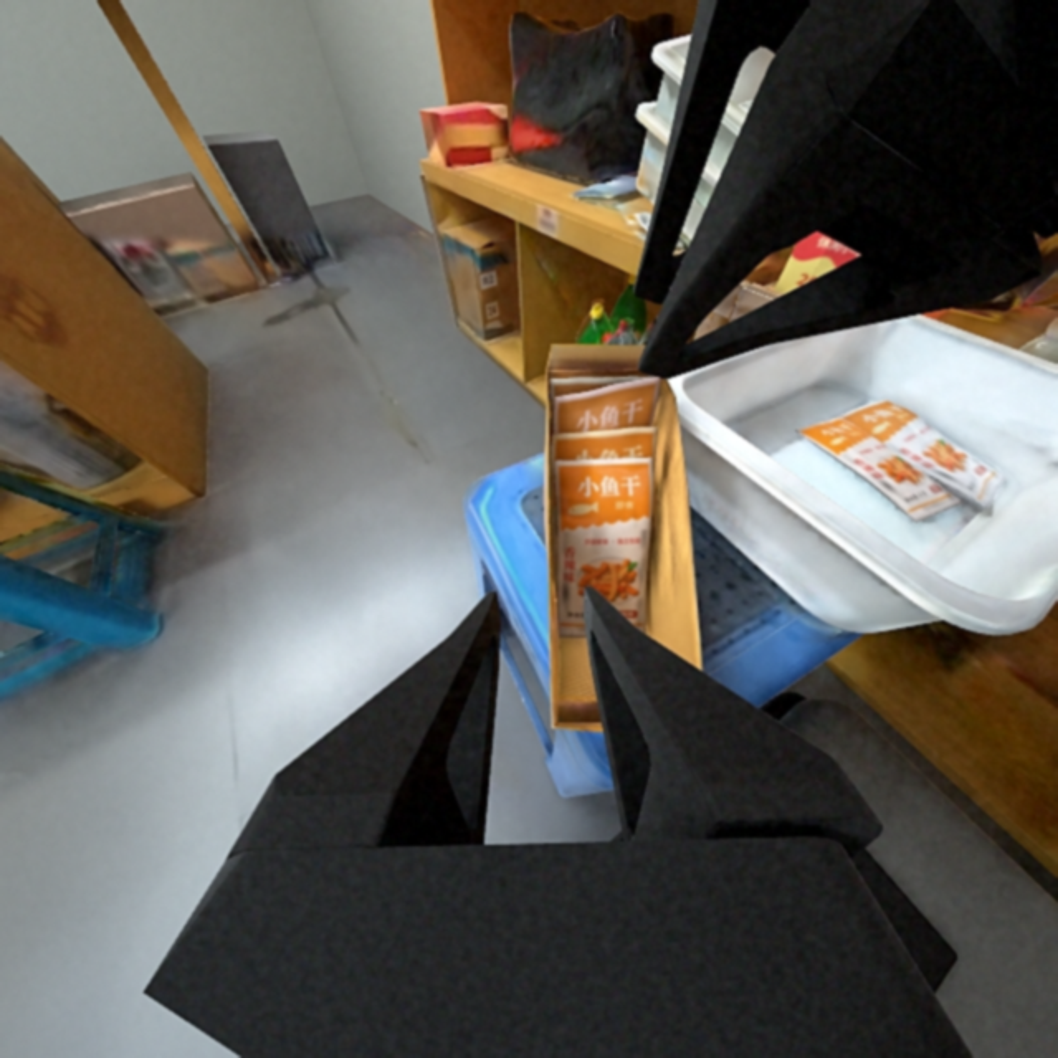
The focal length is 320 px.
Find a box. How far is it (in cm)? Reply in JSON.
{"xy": [481, 128], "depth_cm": 88.7}
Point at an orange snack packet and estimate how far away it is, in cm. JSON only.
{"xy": [617, 409], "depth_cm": 19.6}
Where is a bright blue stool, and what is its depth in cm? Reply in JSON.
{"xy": [42, 595], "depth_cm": 57.6}
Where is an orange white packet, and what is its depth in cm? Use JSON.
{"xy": [956, 465], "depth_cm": 29.1}
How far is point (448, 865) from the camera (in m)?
0.04
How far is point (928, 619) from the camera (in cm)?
16.8
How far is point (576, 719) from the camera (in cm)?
20.0
